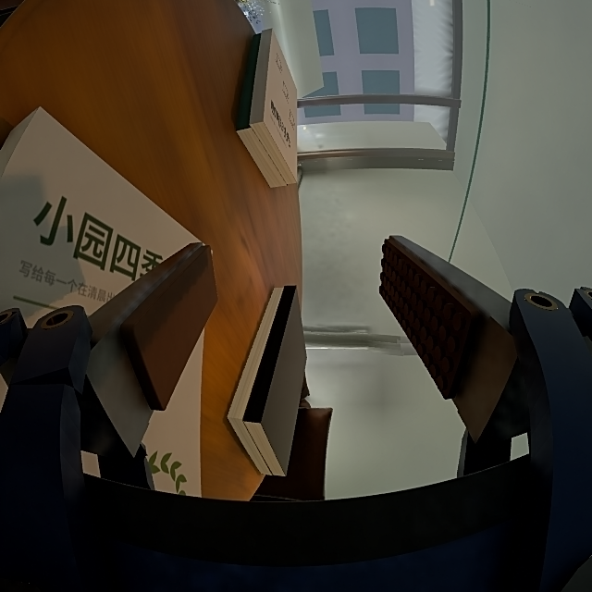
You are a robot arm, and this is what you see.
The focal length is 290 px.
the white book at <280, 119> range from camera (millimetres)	339
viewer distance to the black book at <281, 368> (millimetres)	349
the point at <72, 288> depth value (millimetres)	85
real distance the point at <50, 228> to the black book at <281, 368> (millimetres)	305
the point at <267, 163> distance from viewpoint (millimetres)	363
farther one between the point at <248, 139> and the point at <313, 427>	point at <313, 427>
